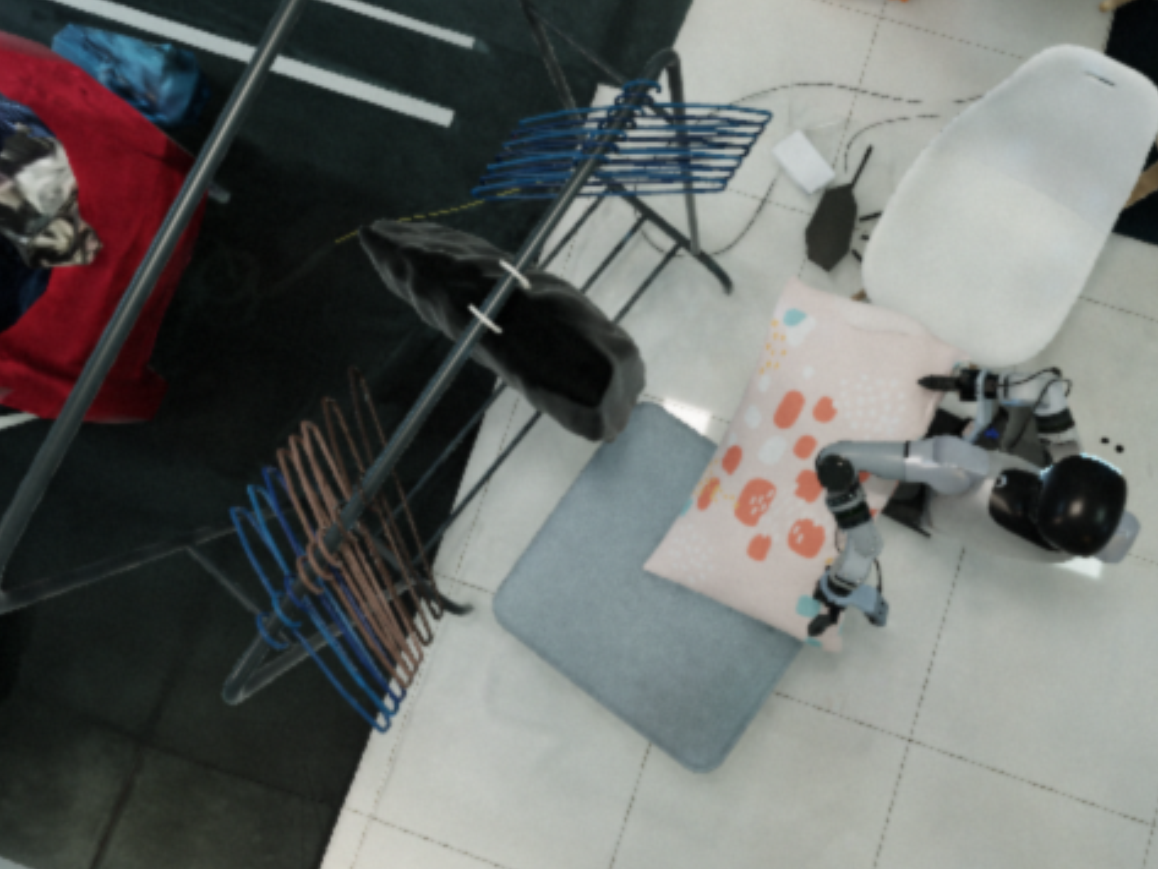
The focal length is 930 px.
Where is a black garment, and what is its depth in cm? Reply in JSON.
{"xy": [534, 346], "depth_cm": 135.2}
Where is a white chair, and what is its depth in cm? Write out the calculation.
Location: (1022, 177)
Edge pixels: (924, 149), (1103, 247)
Span in the image = sqrt((1103 - 924)**2 + (247 - 149)**2) = 204 px
Actual span ~ 42.8 cm
Distance from the camera = focal length * actual span / span in the image = 930 * 42.8 / 204 = 195.1 cm
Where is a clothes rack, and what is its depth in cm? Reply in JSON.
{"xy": [13, 532], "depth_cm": 99.6}
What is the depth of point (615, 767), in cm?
229.7
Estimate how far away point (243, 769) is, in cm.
231.5
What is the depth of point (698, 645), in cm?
196.5
